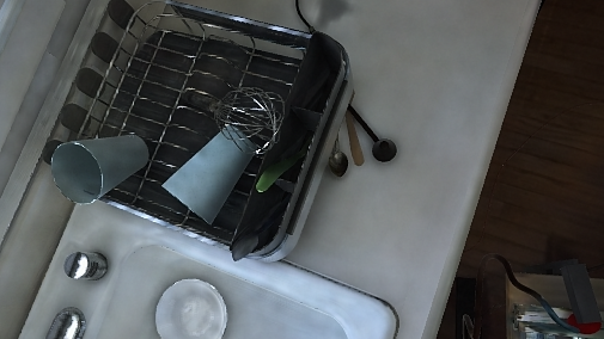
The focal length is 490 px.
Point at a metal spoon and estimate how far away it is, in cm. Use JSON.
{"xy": [341, 158], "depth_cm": 75.5}
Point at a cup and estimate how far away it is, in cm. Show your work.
Pixel: (98, 159)
Edge pixels: (52, 175), (145, 165)
Apparent size = sqrt((145 - 52)^2 + (175 - 165)^2) = 94 px
Physical size ≈ 13.4 cm
Depth = focal length * physical size / apparent size = 490 * 13.4 / 94 = 69.9 cm
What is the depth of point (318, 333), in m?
0.89
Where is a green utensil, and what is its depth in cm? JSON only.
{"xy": [273, 176], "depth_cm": 62.0}
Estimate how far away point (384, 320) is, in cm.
67.9
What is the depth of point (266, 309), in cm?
91.1
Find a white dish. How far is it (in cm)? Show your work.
Pixel: (191, 315)
Edge pixels: (155, 317), (225, 317)
Apparent size = 225 - 155 = 70 px
Physical size ≈ 13.4 cm
Depth = focal length * physical size / apparent size = 490 * 13.4 / 70 = 93.8 cm
